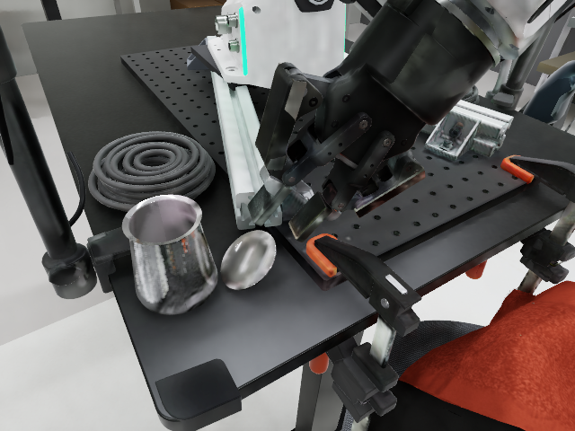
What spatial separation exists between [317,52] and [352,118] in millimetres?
262

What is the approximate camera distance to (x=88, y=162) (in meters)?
0.445

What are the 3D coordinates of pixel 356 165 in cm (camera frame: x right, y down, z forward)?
(4.8, -3.5, 27.5)

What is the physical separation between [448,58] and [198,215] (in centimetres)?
18.2

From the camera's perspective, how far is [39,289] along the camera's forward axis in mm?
1255

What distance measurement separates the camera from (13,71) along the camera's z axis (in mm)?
219

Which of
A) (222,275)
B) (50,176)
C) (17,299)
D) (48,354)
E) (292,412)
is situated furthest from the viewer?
(17,299)

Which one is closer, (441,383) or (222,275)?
(222,275)

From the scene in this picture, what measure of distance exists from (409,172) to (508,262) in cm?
136.8

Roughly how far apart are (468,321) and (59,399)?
3.869 feet

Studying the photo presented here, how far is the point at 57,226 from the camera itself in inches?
11.24

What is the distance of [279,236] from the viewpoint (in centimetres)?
34.9

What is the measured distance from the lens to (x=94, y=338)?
1.130 metres

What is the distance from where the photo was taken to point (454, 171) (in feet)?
1.417

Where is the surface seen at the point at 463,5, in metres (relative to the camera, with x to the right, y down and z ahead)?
(0.092, -0.110, 0.206)

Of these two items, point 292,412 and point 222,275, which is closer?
point 222,275

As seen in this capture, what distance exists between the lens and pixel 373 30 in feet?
0.744
